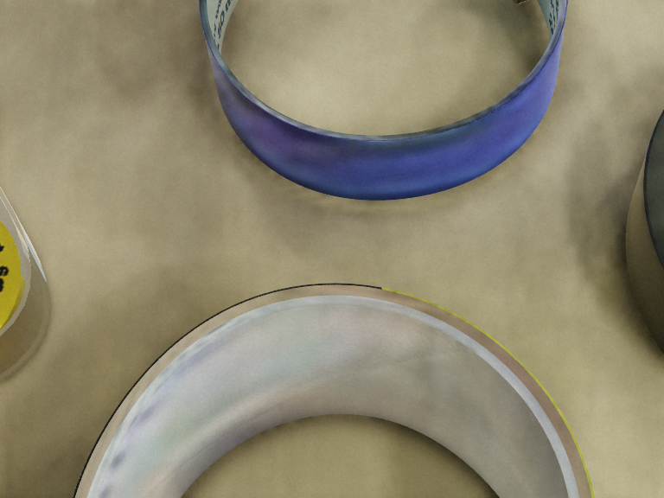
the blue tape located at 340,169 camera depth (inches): 10.8
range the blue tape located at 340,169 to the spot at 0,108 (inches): 3.5
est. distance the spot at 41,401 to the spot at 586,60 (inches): 5.9
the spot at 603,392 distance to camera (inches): 10.3
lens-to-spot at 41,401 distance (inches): 10.5
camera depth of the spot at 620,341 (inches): 10.5
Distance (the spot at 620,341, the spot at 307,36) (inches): 4.3
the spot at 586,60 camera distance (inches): 11.9
